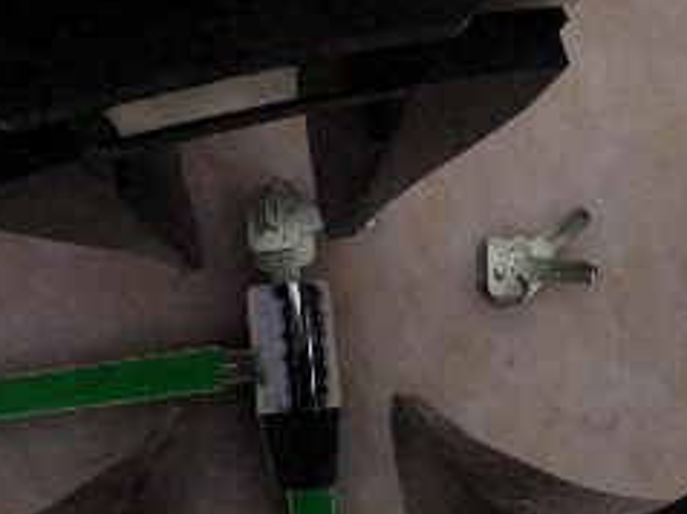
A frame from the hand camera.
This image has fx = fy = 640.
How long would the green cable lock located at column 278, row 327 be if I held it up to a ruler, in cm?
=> 5.5 centimeters
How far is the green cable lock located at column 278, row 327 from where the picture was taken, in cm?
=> 16.4 centimeters
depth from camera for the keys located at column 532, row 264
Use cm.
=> 18.2 centimeters
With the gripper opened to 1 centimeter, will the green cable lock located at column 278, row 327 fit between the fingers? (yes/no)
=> no
